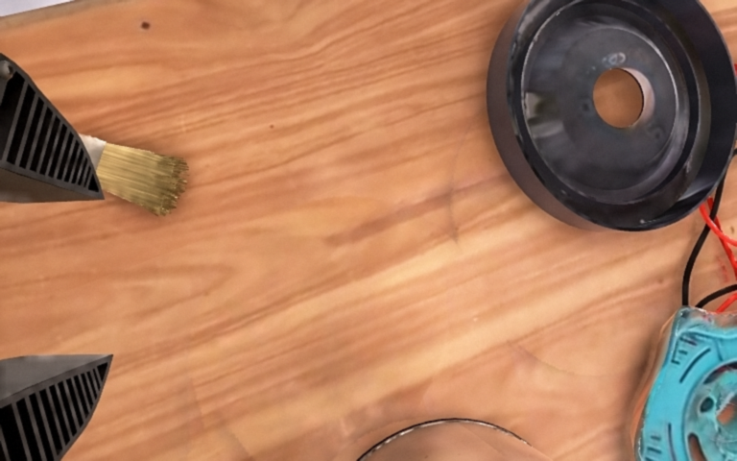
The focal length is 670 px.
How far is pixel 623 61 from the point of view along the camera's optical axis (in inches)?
15.13

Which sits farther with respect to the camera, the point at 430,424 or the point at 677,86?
the point at 677,86

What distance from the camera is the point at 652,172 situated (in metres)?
0.398

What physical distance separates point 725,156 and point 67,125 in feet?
1.207

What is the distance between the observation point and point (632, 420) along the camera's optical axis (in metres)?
0.387

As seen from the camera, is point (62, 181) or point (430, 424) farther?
point (430, 424)

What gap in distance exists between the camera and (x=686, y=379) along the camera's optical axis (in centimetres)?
38.9

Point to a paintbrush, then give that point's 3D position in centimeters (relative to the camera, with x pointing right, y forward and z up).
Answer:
(148, 170), at (-10.4, 31.4, 2.8)

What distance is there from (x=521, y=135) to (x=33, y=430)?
11.79 inches

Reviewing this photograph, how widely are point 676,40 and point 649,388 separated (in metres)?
0.207

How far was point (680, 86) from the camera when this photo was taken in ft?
1.340

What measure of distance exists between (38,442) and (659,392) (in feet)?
1.126

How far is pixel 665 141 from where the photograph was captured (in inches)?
15.40

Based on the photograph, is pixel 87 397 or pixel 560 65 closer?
pixel 87 397

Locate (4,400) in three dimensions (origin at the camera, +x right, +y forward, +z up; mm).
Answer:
(-70, 128, -33)

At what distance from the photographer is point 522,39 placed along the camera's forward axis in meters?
0.378

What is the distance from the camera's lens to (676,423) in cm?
38.5

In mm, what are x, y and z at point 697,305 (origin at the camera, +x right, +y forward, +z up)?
(201, 408, -46)
